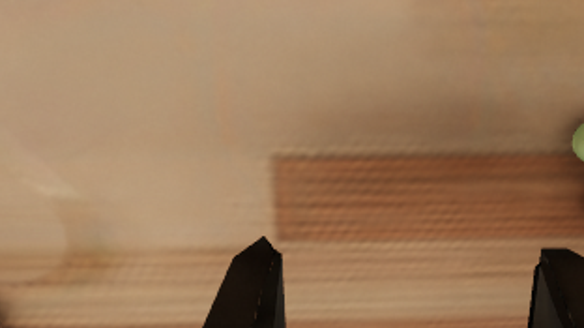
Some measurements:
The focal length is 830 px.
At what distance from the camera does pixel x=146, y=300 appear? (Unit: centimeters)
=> 26.9cm
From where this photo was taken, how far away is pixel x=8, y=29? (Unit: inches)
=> 8.9in
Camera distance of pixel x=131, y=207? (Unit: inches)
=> 9.9in
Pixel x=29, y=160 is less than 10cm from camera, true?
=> no
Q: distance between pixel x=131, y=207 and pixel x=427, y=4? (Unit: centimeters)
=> 10.6cm
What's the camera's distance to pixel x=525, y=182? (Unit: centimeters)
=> 24.4cm
